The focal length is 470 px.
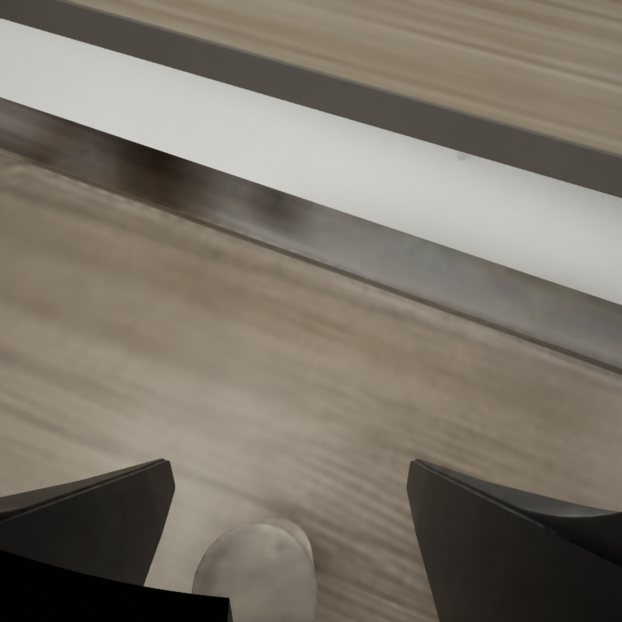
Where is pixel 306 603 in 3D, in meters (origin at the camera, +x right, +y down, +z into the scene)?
(-0.001, 0.067, 0.107)

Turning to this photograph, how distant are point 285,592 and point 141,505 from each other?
0.127 feet

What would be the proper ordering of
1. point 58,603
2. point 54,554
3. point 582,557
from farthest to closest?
point 54,554, point 582,557, point 58,603

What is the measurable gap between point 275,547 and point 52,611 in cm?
10.7

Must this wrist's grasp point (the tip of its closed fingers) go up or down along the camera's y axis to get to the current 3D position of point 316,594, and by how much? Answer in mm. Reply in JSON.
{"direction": "down", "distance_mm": 21}

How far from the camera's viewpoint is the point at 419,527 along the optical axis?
11.6cm

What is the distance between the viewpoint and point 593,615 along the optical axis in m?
0.050

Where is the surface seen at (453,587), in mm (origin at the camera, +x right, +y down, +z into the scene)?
(28, 55, 93)

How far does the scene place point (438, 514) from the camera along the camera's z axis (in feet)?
0.332

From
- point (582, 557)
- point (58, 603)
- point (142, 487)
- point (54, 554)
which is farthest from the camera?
point (142, 487)

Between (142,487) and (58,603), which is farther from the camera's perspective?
(142,487)

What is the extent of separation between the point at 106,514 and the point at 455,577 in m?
0.069

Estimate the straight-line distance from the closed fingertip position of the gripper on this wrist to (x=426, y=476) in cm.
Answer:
3.9

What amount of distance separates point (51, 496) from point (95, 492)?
0.034 feet

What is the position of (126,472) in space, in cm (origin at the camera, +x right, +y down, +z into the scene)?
(-4.0, 3.5, 10.1)

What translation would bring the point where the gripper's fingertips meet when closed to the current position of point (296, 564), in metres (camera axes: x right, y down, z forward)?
(0.002, 0.015, -0.019)

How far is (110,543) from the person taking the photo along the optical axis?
3.63 inches

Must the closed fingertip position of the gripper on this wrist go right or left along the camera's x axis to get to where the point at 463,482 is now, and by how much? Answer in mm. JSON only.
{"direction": "right", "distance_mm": 35}

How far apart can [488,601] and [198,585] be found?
66mm

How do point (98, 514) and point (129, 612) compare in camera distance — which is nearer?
point (129, 612)

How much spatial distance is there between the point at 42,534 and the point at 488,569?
70 millimetres

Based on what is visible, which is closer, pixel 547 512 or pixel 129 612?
pixel 129 612

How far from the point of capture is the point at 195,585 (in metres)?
0.109

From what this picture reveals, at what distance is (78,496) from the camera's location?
80 millimetres

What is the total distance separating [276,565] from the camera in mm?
110

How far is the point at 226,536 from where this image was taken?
0.113 metres

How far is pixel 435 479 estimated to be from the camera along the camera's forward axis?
0.337 feet
